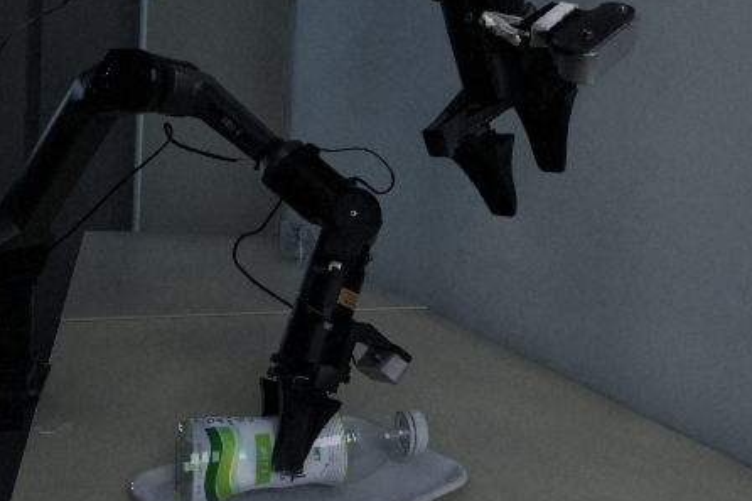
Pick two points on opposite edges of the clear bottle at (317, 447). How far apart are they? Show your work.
True size: about 21.8 cm
Edge pixels: (171, 464), (416, 437)
Size in pixels = sqrt((416 - 171)^2 + (464 - 437)^2) = 246 px
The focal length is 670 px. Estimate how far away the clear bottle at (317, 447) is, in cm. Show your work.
Distance from the camera = focal length * true size / size in pixels = 670 * 21.8 / 246 = 59.4 cm
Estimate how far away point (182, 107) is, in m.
0.660
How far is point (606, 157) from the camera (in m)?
0.923
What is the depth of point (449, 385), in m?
0.918
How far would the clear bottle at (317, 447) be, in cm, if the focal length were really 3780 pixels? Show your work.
Distance from the camera = focal length * true size / size in pixels = 3780 * 21.8 / 246 = 335.0 cm
